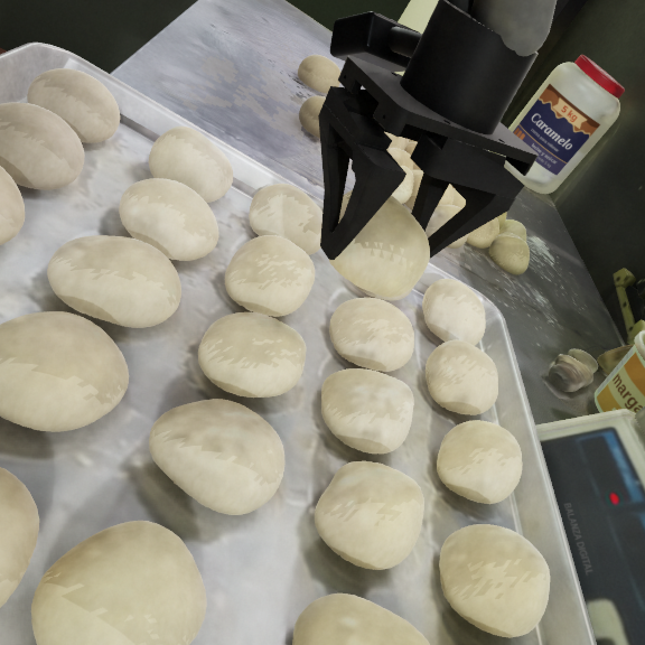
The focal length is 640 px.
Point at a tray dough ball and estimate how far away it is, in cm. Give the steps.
Position in the image: (267, 364)
Endpoints: (202, 338), (302, 371)
Span in pixels = sqrt((302 - 202)^2 + (371 - 338)^2) = 105 px
Actual span: about 6.2 cm
Depth = focal length * actual span / span in pixels = 640 * 6.2 / 105 = 37.8 cm
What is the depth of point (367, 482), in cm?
33.4
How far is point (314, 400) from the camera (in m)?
0.421
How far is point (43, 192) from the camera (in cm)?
41.4
